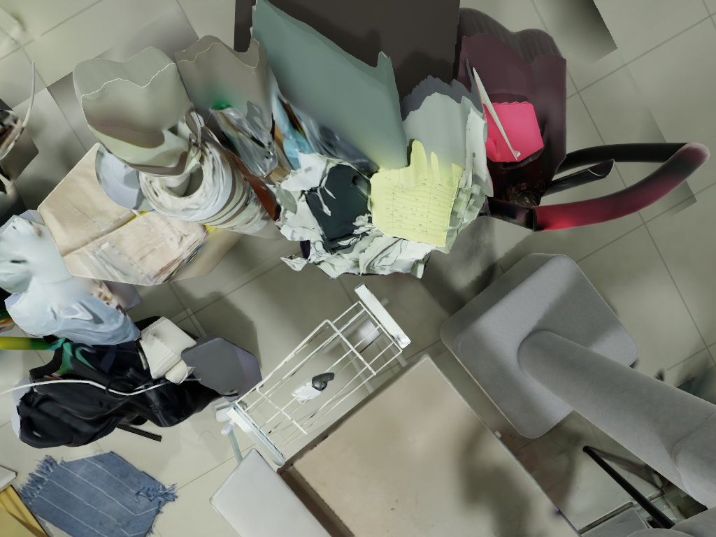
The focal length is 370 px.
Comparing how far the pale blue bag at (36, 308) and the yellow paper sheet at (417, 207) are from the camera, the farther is the pale blue bag.
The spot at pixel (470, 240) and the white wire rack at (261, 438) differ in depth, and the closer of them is the white wire rack at (261, 438).
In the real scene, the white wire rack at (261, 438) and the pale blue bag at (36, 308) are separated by 0.93 m, point to point.
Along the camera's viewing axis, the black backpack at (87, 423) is 1.22 m out.
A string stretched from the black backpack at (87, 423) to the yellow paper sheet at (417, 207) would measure 1.29 m.
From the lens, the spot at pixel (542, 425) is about 1.31 m away.
